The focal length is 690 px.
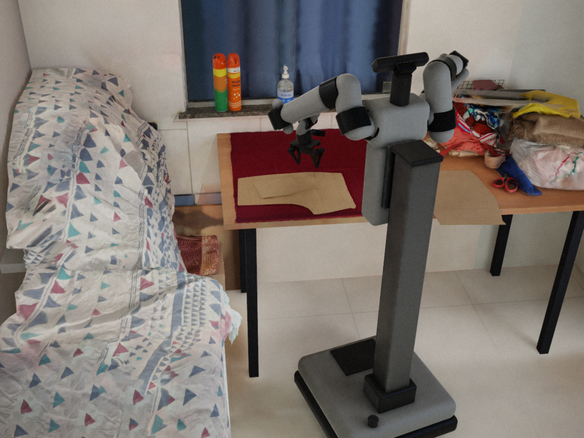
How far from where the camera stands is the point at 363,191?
227.0 cm

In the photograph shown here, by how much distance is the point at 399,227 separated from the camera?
7.102 ft

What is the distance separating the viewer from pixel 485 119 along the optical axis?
9.336ft

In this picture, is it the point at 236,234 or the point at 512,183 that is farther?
the point at 236,234

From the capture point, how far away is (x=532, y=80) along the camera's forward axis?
3092 mm

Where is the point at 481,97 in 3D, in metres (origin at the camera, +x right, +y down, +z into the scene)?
(0.790, -0.508, 2.895)

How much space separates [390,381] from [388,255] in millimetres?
518

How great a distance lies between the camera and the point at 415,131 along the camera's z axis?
2.141m

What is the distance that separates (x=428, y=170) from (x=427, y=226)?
0.204m

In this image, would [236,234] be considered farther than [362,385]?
Yes

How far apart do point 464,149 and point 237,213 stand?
3.319 ft

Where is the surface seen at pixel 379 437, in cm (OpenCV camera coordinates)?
(31.5, 78.8, 249.6)

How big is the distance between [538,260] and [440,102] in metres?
1.841

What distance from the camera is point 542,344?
3071 millimetres

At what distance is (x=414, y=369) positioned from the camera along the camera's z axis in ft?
8.988

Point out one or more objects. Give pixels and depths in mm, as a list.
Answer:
- blue folded cloth (528, 189): 2609 mm
- brown blanket (554, 129): 2615 mm
- white plastic bag (557, 164): 2587 mm

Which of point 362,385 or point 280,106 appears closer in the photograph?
point 280,106

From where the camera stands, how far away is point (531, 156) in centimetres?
264.5
